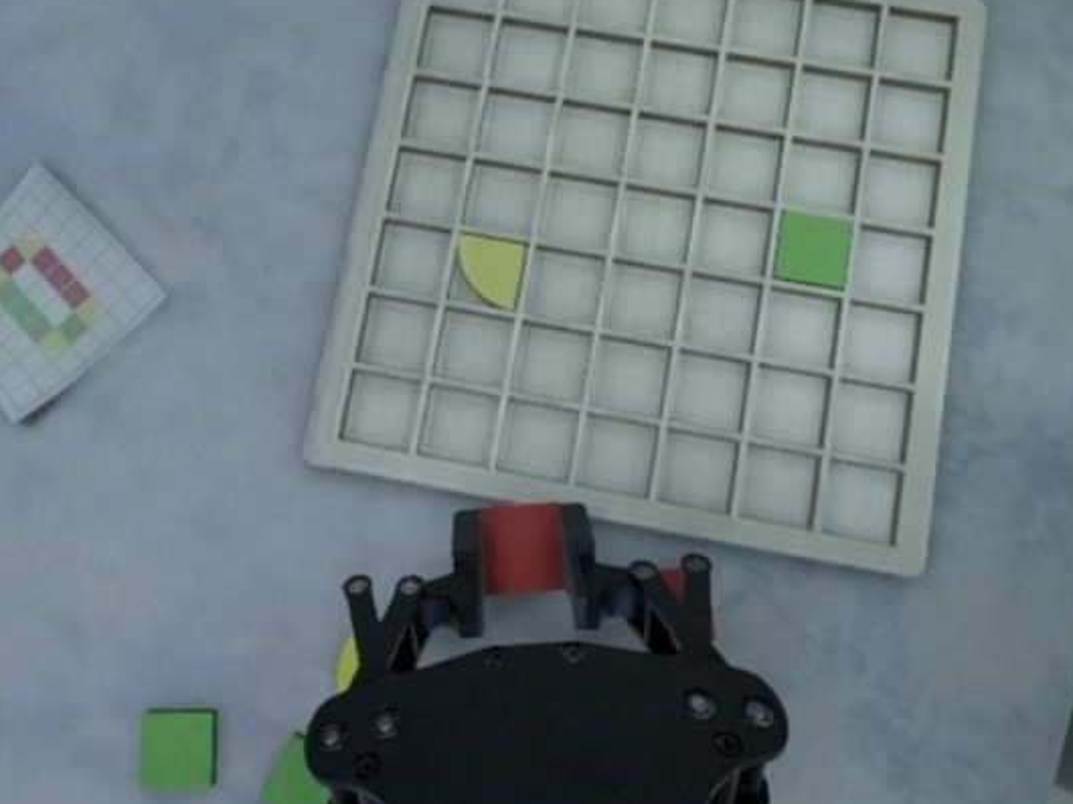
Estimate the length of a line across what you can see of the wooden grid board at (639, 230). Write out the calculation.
Real size: about 22.4 cm
Edges: (362, 178), (955, 290)
Size in pixels = sqrt((955 - 362)^2 + (290 - 178)^2) = 603 px
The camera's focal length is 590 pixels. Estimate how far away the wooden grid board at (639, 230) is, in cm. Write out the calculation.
Distance from the camera = focal length * real size / size in pixels = 590 * 22.4 / 603 = 21.9 cm
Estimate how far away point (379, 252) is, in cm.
22.7
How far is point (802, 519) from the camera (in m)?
0.21
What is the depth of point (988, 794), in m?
0.21
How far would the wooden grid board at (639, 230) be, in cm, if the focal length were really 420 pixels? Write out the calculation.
Distance from the camera = focal length * real size / size in pixels = 420 * 22.4 / 603 = 15.6 cm
